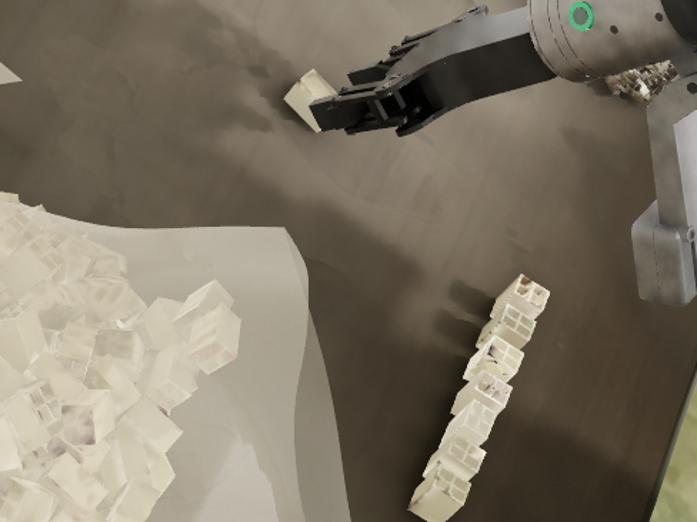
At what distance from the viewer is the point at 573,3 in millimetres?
1328

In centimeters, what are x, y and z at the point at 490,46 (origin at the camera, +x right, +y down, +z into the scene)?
(6.6, -9.9, 137.4)

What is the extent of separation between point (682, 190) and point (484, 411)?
0.474 feet

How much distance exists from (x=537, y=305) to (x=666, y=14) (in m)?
0.214

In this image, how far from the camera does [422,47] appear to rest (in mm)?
1431

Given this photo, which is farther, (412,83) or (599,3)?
(412,83)

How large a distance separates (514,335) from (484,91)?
0.428 ft

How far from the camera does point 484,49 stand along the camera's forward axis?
1.377m

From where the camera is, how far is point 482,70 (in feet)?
4.544

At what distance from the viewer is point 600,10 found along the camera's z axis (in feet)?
4.331

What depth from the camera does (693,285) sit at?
1.396 metres

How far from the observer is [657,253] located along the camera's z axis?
1.385 meters

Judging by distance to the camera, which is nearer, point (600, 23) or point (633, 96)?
point (600, 23)

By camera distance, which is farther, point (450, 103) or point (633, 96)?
point (633, 96)

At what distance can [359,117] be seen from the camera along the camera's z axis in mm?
1434

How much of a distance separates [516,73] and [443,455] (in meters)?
0.182

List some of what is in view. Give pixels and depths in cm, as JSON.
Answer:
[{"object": "loose cream connector block", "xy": [446, 502], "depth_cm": 137.7}]

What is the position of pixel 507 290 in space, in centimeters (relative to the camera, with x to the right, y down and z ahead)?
(7.9, 1.5, 147.5)
